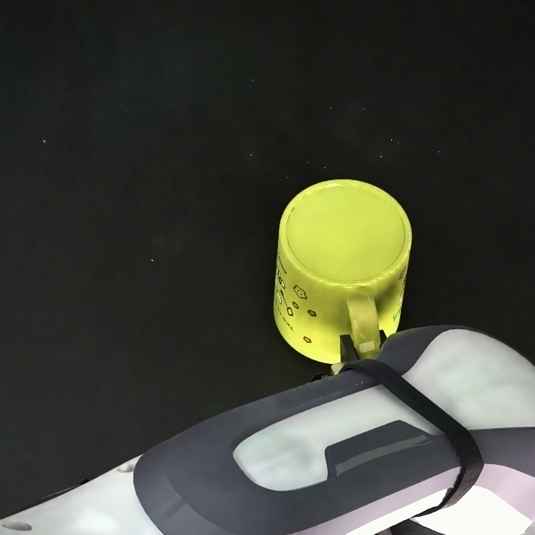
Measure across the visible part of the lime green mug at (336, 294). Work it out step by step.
Real span ≈ 12.4 cm
Opposite edges: (327, 363), (353, 180)
Span in the image = √((353 - 327)² + (363 - 180)²) = 185 px
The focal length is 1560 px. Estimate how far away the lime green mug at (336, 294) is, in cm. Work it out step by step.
Distance from the camera = focal length × real span / span in the image = 1560 × 12.4 / 185 = 104.6 cm
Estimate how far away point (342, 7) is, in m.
1.163
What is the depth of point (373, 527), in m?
0.574
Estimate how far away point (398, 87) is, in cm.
113.9
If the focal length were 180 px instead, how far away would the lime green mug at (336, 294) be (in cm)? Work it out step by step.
Distance from the camera = focal length × real span / span in the image = 180 × 12.4 / 185 = 12.1 cm
